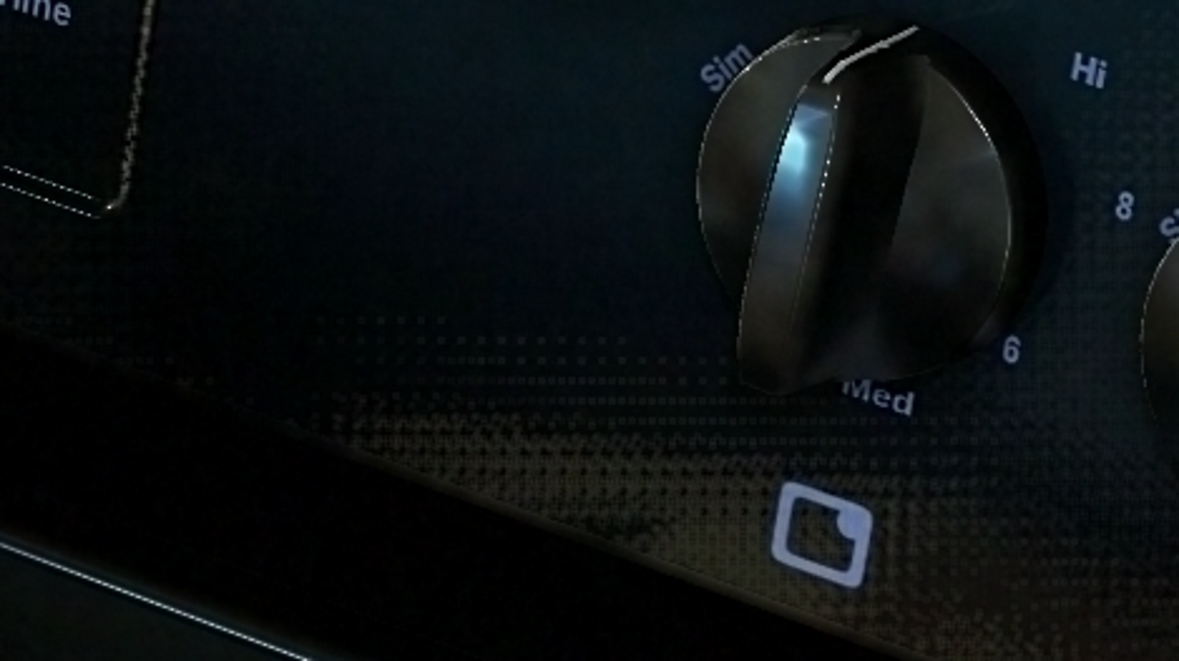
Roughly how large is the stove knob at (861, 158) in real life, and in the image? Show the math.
Real span ≈ 5.1 cm
Opposite edges: (825, 20), (918, 373)
Apparent span = √((918 - 825)² + (373 - 20)²) = 365 px
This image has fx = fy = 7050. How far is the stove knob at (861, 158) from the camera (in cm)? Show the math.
Depth = focal length × real span / apparent span = 7050 × 5.1 / 365 = 98.5 cm
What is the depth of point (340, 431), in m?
1.04
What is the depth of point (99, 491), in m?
1.09
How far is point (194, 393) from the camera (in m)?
1.05
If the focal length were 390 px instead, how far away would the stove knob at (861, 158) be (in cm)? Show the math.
Depth = focal length × real span / apparent span = 390 × 5.1 / 365 = 5.4 cm
